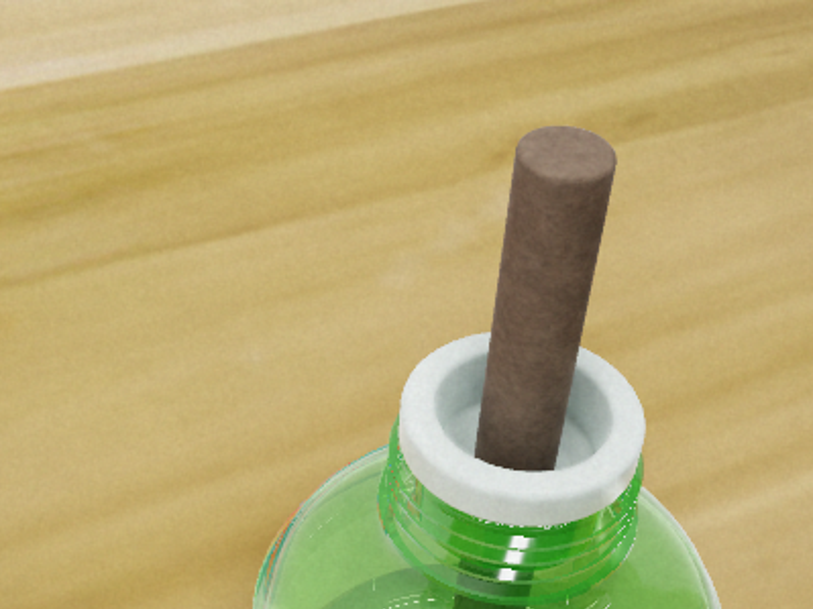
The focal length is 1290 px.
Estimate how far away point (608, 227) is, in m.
0.214
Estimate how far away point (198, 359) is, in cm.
18.6
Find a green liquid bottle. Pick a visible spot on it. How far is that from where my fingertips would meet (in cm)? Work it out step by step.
Where the fingertips would meet: at (451, 598), depth ≈ 10.8 cm
Green liquid bottle: at (502, 512), depth ≈ 10.0 cm
Forward = object depth - fingertip depth = 10.0 - 10.8 = -0.8 cm
Right of the fingertips ≈ 0.3 cm
Down from the fingertips ≈ -0.7 cm
Straight-line distance = √(forward² + right² + down²) = √((-0.8)² + 0.3² + (-0.7)²) = 1.1 cm
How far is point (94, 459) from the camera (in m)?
0.171
